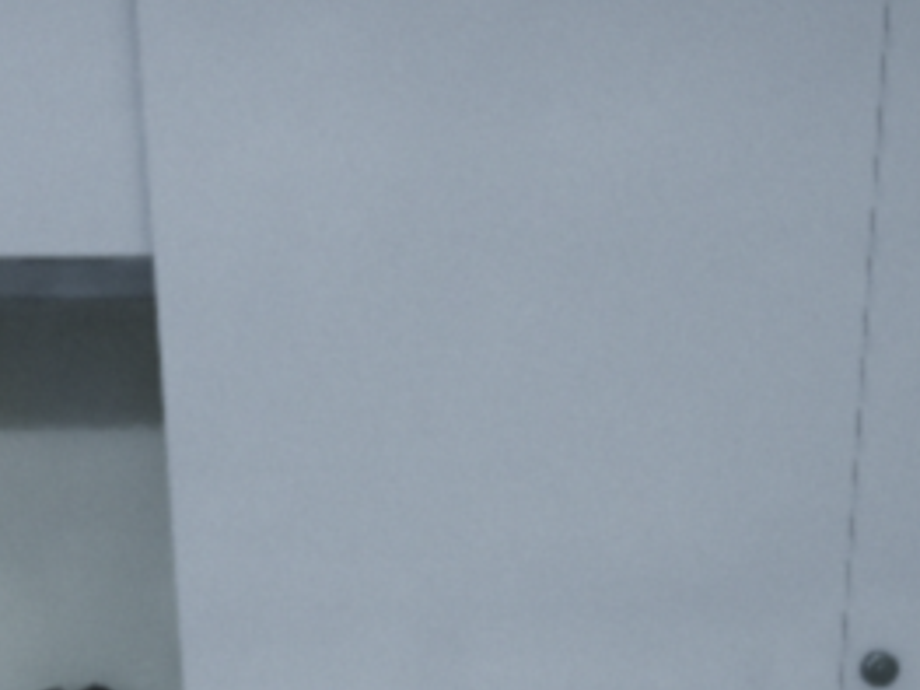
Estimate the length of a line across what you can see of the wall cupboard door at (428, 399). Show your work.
Real size: about 41.3 cm
Opposite edges: (165, 399), (859, 399)
Apparent size = 859 - 165 = 694 px
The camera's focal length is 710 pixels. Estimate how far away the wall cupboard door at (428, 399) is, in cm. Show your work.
Distance = focal length * real size / apparent size = 710 * 41.3 / 694 = 42.3 cm
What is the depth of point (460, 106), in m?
0.389
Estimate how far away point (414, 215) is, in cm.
39.5
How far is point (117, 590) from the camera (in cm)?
74.0
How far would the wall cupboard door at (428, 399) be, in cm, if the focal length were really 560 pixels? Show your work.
Distance = focal length * real size / apparent size = 560 * 41.3 / 694 = 33.3 cm
